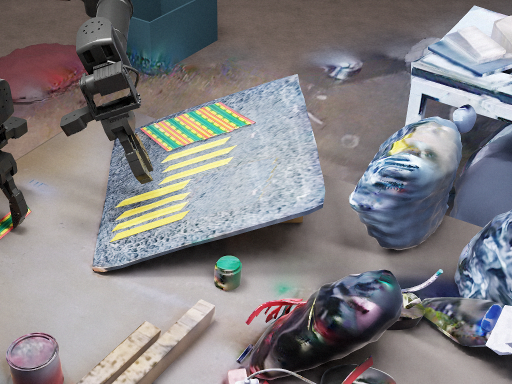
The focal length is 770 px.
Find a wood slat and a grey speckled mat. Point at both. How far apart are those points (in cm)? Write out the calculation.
Wood slat: at (197, 318), depth ≈ 150.5 cm
Grey speckled mat: at (278, 160), depth ≈ 176.2 cm
Difference in the image plane ≈ 36.0 cm
Depth difference = 176.2 − 150.5 = 25.7 cm
Straight-line distance = √(difference in the image plane² + depth difference²) = √(36.0² + 25.7²) = 44.2 cm
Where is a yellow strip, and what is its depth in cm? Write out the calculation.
Location: (163, 201)
Opposite edges: (119, 216), (188, 194)
Size in the image = √((188 − 119)² + (216 − 194)²) = 72 px
Real size ≈ 17.0 cm
Depth = focal length × real size ÷ size in the image = 770 × 17.0 ÷ 72 = 181.8 cm
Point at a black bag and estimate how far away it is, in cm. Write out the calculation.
Location: (332, 325)
Opposite edges: (254, 347), (402, 297)
Size in the image = √((402 − 254)² + (347 − 297)²) = 156 px
Real size ≈ 29.8 cm
Depth = focal length × real size ÷ size in the image = 770 × 29.8 ÷ 156 = 147.1 cm
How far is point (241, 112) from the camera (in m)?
1.981
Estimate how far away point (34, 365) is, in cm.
134.5
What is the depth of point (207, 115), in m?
2.015
